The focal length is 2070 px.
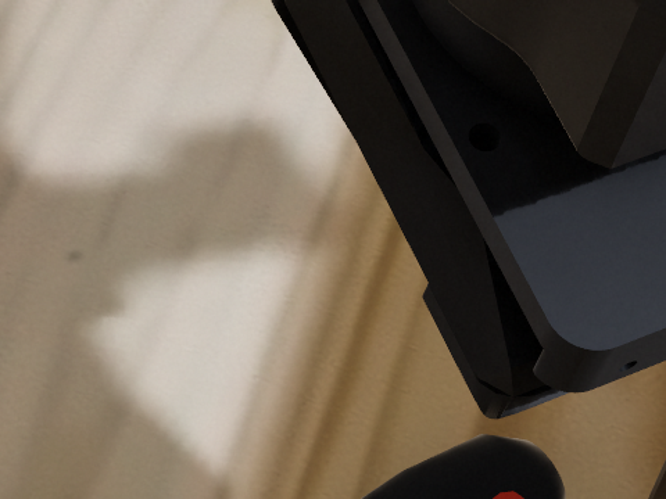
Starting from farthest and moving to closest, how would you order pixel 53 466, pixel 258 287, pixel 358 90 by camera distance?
pixel 258 287 > pixel 53 466 > pixel 358 90

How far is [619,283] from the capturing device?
24.6 cm

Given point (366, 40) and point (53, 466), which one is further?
point (53, 466)

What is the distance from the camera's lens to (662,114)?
0.728ft

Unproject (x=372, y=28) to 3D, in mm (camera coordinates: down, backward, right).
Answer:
(-28, -266, 5)

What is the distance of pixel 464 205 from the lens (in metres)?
0.265

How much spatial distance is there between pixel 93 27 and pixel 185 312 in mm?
83

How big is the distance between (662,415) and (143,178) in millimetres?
129

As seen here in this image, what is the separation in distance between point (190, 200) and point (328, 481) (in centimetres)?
7.7

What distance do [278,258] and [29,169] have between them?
6.0 centimetres

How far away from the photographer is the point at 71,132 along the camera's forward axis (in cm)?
48.0

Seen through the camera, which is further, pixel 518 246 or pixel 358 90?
pixel 358 90

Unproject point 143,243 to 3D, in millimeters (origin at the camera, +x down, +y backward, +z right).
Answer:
(-1, -465, -42)

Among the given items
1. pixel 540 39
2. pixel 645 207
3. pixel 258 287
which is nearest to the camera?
pixel 540 39

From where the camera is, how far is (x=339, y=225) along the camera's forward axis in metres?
0.474

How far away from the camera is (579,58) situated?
220 millimetres

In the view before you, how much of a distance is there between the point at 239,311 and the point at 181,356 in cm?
1.8

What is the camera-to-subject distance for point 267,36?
50.2 centimetres

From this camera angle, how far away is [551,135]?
25.4 centimetres

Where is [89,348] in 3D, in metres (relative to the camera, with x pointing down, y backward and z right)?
(0.021, -0.448, -0.053)

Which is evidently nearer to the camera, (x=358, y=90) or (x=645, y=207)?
(x=645, y=207)

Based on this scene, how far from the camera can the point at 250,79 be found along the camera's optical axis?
0.494 m

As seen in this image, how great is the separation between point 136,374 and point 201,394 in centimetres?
1.5
